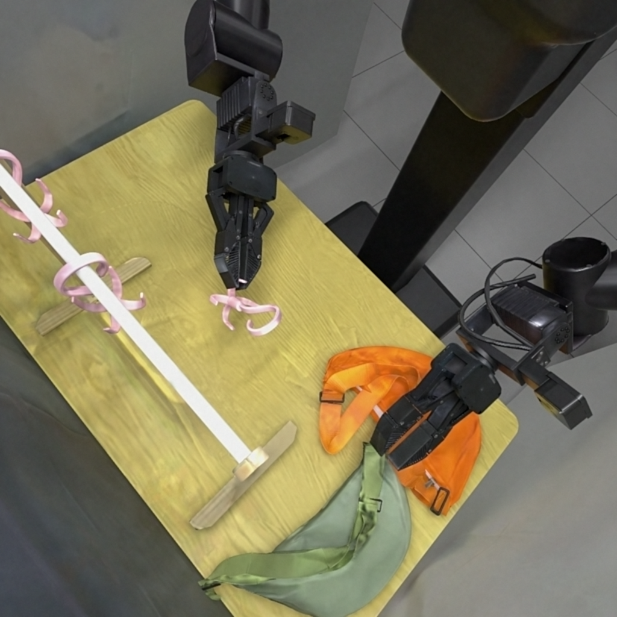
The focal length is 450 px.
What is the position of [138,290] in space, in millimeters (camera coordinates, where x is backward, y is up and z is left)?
(-866, 35, 330)

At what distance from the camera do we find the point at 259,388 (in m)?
0.83

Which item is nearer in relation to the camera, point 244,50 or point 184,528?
point 244,50

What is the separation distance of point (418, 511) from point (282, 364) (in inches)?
14.06

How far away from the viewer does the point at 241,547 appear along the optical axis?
0.74 m

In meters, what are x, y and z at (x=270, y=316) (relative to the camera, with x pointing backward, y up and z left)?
(-0.882, -0.016, 0.075)

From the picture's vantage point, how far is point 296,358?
2.822 feet

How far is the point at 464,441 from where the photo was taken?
83.7 centimetres

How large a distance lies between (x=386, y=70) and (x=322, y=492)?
81.35 inches

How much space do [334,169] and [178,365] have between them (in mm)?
1361

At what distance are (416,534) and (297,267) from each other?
545 mm

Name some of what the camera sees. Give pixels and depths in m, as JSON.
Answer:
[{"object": "orange bag", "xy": [353, 375], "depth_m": 0.818}, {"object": "pink hook", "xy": [70, 269], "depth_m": 0.369}, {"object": "wooden clothes rack", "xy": [219, 428], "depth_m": 0.343}]

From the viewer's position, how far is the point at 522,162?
2082 mm

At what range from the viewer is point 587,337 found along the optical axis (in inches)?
23.55

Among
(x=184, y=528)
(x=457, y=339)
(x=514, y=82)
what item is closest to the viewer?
(x=514, y=82)

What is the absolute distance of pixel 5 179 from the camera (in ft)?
1.29

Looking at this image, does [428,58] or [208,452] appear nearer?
[428,58]

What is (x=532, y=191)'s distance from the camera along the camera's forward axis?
2029 millimetres
